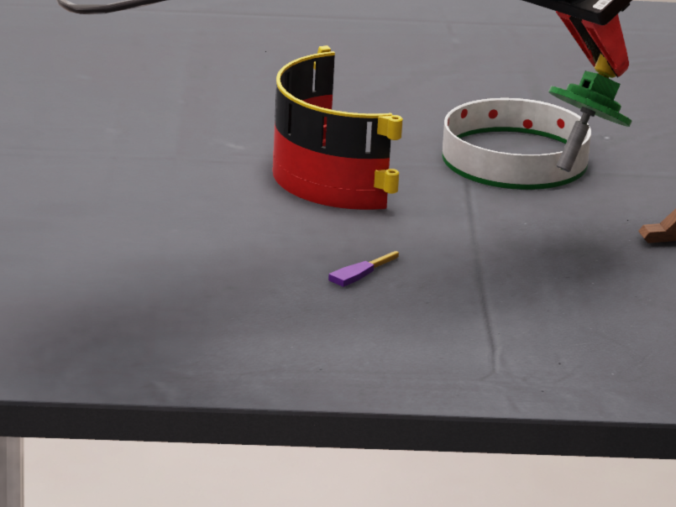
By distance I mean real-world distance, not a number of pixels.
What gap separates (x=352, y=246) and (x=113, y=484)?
1.517 m

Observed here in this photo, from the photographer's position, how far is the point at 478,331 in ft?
6.416

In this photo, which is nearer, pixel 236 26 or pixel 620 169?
pixel 620 169

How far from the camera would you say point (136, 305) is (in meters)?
1.966

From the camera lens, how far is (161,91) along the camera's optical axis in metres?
2.357

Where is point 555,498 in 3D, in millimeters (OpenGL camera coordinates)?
(300, -337, -3550)

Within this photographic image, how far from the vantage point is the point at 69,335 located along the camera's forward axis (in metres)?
1.918

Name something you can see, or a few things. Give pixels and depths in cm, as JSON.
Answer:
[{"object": "green stepped disc", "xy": [598, 95], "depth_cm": 201.6}, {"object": "white ring band", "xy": [489, 164], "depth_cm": 219.3}, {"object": "curved wall", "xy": [328, 173], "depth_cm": 213.4}, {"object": "key", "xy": [363, 269], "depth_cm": 202.6}]

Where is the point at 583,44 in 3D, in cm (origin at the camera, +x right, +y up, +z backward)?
(19.3, 16.5, -203.2)

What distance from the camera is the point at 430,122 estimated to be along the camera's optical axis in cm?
232.3

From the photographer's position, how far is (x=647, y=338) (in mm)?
1958

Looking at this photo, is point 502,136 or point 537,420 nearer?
point 537,420

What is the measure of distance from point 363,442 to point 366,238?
11.46 inches

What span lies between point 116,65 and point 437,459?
135.2 cm

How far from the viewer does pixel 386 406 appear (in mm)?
1842

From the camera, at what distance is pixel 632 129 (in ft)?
7.646

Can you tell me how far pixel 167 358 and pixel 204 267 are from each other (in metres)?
0.155

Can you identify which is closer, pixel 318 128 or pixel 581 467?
pixel 318 128
